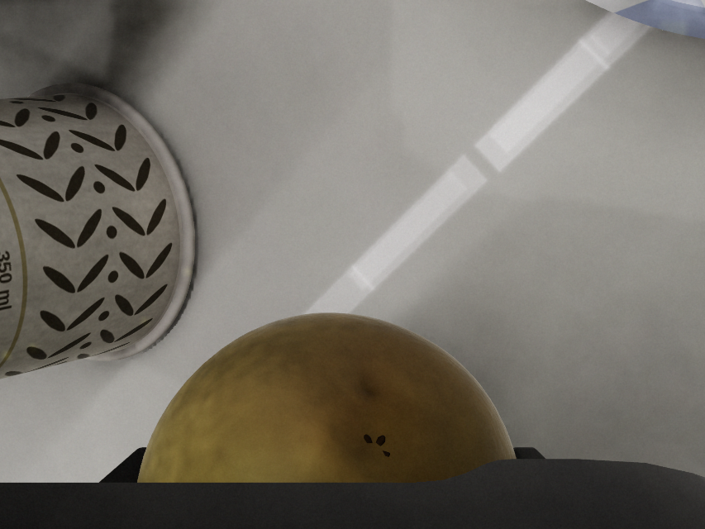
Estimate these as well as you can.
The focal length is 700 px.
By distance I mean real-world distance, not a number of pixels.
| range the spot at pixel x=319, y=192 to the spot at pixel x=70, y=115 | 7 centimeters |
| camera depth of the spot at pixel x=291, y=426 | 10 centimeters |
| the spot at pixel x=649, y=0 depth value | 12 centimeters |
| more distant of the spot at pixel x=145, y=95 / the spot at pixel x=588, y=342 | The spot at pixel x=145, y=95 |
| the spot at pixel x=258, y=158 distance from lens | 20 centimeters |
| the spot at pixel x=319, y=192 depth value | 19 centimeters |
